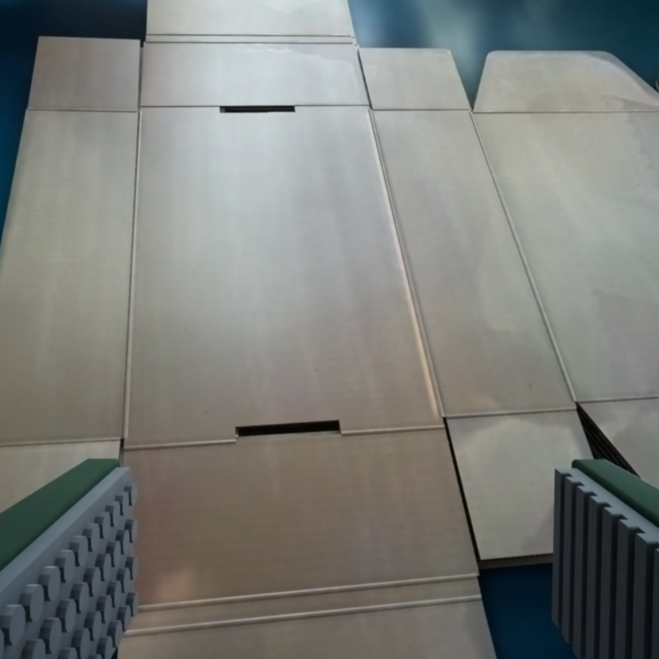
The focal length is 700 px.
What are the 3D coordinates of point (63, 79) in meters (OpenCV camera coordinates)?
(-0.128, -0.121, 0.335)

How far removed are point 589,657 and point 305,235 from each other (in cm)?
22.9

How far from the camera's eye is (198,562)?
0.217m

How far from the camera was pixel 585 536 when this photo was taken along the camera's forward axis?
88 mm

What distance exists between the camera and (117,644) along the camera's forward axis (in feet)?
0.289

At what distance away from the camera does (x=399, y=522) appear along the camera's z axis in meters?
0.230

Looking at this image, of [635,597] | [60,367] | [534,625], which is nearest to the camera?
[635,597]

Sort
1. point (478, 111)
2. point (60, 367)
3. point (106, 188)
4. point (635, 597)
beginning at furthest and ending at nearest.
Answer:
point (478, 111)
point (106, 188)
point (60, 367)
point (635, 597)

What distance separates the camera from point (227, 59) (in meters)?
0.360

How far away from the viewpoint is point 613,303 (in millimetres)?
290

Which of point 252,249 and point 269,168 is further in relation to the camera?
point 269,168

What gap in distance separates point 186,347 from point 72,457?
0.056 metres

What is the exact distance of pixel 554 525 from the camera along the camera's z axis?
9.8 cm

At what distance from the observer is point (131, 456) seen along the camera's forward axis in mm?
234

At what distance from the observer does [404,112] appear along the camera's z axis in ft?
1.143

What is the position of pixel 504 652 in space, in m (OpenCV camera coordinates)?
(0.055, 0.102, 0.223)

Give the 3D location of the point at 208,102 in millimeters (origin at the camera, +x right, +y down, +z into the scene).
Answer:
(-59, -111, 340)

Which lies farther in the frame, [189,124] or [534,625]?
[189,124]

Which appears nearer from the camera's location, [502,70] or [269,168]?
[269,168]

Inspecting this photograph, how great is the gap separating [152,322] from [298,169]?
0.103 metres

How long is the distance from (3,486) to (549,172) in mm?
266

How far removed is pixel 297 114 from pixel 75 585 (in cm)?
29.6

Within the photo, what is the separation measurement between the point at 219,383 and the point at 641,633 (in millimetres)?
195
